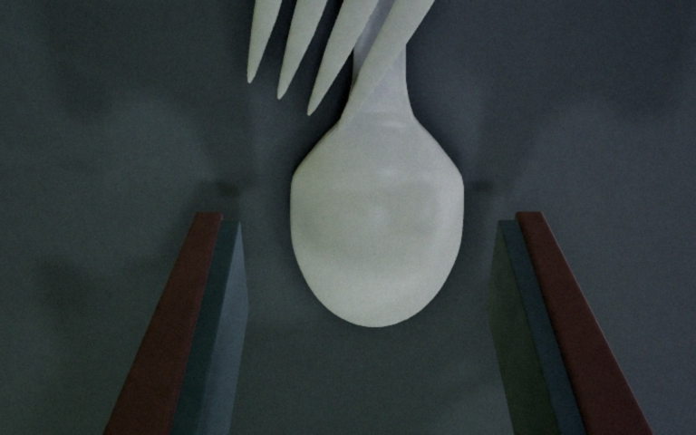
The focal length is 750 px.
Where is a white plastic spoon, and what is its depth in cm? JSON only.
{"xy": [354, 245], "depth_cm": 13.9}
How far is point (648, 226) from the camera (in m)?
0.153
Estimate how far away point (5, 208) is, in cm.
15.1
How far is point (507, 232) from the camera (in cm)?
11.8
